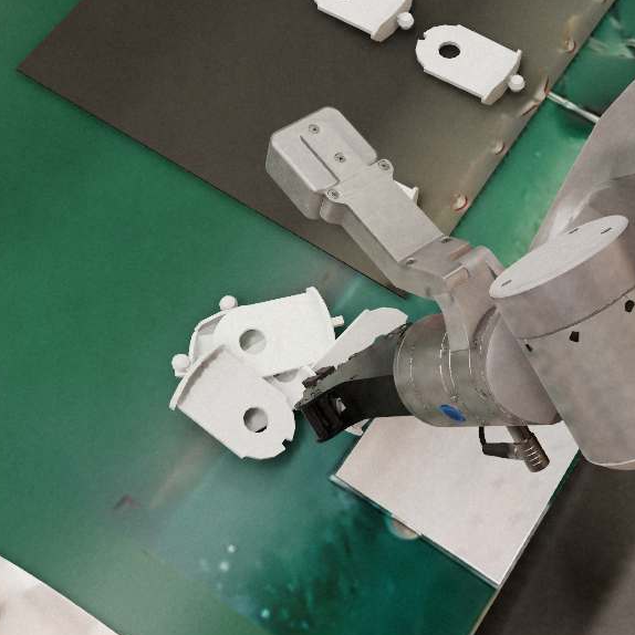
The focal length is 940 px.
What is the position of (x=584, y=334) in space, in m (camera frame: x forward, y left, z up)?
(0.337, -0.096, -0.006)

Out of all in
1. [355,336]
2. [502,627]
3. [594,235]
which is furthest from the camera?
[502,627]

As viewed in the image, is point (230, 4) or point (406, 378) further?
point (230, 4)

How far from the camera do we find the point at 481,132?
779mm

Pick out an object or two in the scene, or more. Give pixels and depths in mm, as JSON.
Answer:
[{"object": "white plastic component", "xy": [205, 384], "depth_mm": 652}]

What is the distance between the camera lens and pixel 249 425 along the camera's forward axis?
66.4 cm

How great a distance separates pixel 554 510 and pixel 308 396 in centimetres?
68.1

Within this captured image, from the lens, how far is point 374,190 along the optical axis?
44.4cm

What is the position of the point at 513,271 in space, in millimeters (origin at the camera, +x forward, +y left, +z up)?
(371, -77, 18)

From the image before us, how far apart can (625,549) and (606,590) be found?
55mm

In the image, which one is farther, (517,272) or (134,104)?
(134,104)

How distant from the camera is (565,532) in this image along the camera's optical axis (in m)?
1.10

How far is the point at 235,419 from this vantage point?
2.134 feet

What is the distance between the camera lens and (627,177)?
0.37 m

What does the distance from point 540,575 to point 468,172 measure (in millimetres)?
546

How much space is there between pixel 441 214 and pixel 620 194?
36.5 cm

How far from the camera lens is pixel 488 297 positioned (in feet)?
1.35

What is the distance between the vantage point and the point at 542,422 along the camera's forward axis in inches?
15.48
